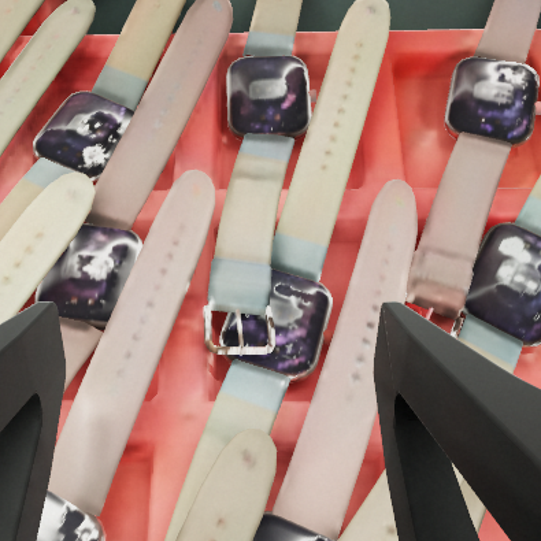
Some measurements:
> Euclidean distance, fingertips → pixel <267, 247>? Reply in plain English.
Measured from the fingertips, pixel <267, 247> is 6.0 inches away.
> If I'm looking through this camera, how far away is the cream watch at pixel <341, 96>? Reply in plain English.
Measured from the camera, the cream watch at pixel <341, 96> is 11.3 inches away.
> Where's the pink watch at pixel <503, 100> relative to the claw, left or right? Reply in plain English.
The pink watch at pixel <503, 100> lies to the gripper's right.
> Determine the axial distance between the fingertips and the pink watch at pixel <503, 100>. Reply in plain English.
The fingertips would draw level with the pink watch at pixel <503, 100> after a forward move of 7.5 inches.
> Left or right of the claw is the cream watch at pixel <341, 96>? Reply in plain English.
To grasp the cream watch at pixel <341, 96>, the jaws have to slide right.
> sideways move needed to align with pixel <422, 91>? Reply in plain English.
To line the gripper up with pixel <422, 91>, it needs to move 3.4 inches right.
